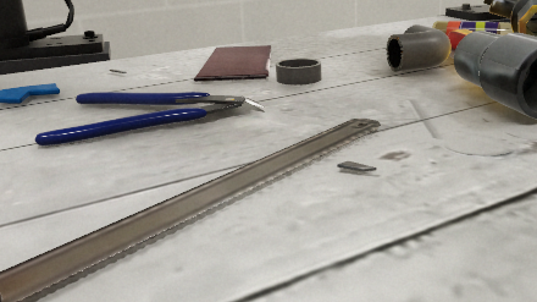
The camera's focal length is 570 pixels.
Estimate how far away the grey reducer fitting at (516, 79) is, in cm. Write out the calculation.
Physical span: about 4.1 cm
Edge pixels: (510, 107), (528, 34)
Span in pixels = sqrt((528 - 510)^2 + (107 - 34)^2) = 75 px
Distance from the camera = focal length * physical span / span in pixels = 570 * 4.1 / 75 = 31.2 cm
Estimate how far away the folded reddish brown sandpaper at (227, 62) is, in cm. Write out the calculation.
Physical span: about 5.3 cm
Edge pixels: (203, 64), (269, 61)
Span in pixels = sqrt((269 - 203)^2 + (64 - 61)^2) = 66 px
Distance from the camera = focal length * physical span / span in pixels = 570 * 5.3 / 66 = 45.8 cm
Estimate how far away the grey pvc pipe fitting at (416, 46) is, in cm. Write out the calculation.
Physical span: about 4.8 cm
Edge pixels: (387, 50), (450, 43)
Span in pixels = sqrt((450 - 387)^2 + (50 - 43)^2) = 63 px
Distance from the camera = focal length * physical span / span in pixels = 570 * 4.8 / 63 = 43.4 cm
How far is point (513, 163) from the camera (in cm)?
25.2
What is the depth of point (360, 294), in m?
0.163
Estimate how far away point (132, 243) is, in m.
0.189
